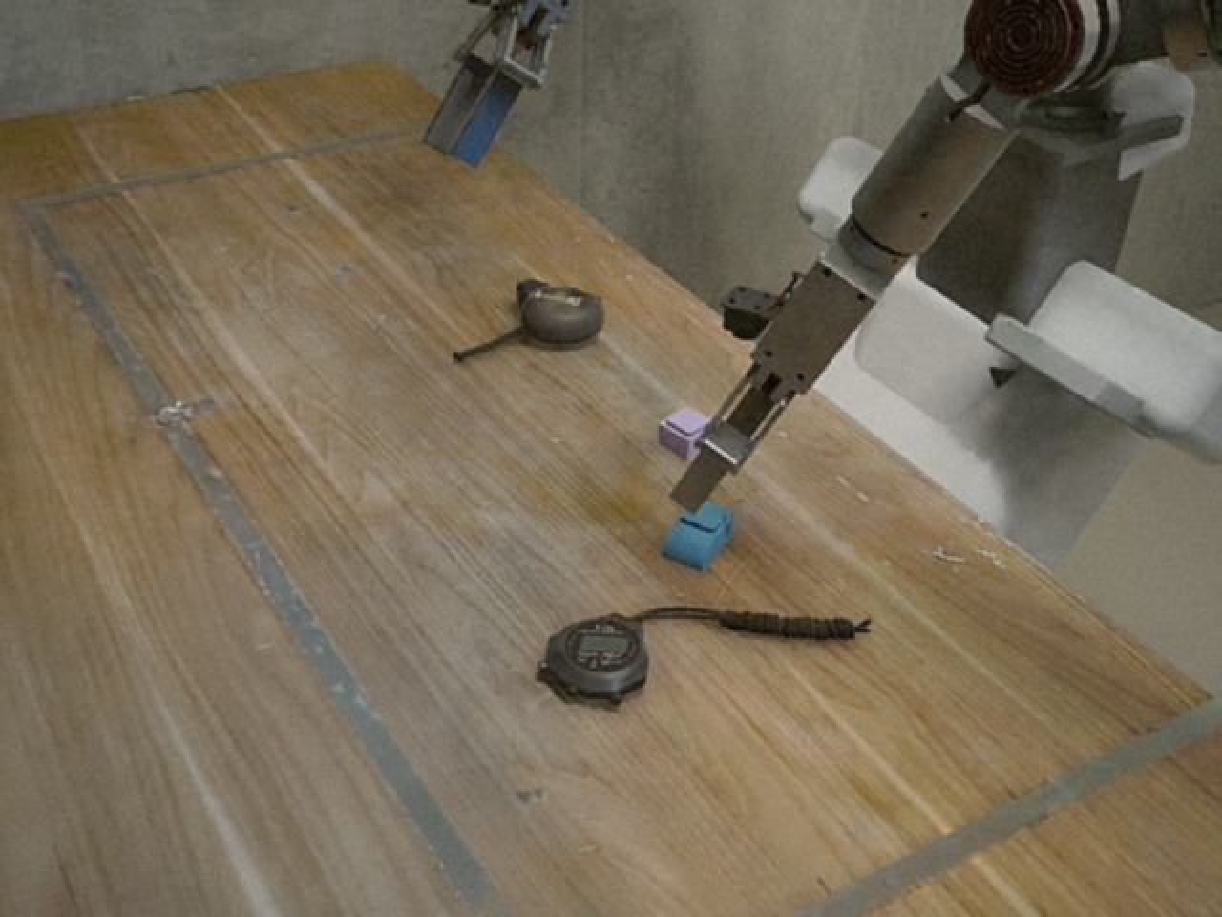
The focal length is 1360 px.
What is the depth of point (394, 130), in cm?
151.5
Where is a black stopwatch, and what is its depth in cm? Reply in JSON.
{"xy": [613, 658], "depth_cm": 83.3}
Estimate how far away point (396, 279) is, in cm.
124.1
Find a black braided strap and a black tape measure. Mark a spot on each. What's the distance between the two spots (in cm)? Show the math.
Black braided strap: pixel (837, 629), depth ≈ 87.0 cm
Black tape measure: pixel (543, 318), depth ≈ 113.5 cm
Gap across the image ≈ 30.3 cm
Depth gap = 113.5 - 87.0 = 26.5 cm
Total distance = √(gap across the image² + depth gap²) = √(30.3² + 26.5²) = 40.3 cm
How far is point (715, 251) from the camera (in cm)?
217.0
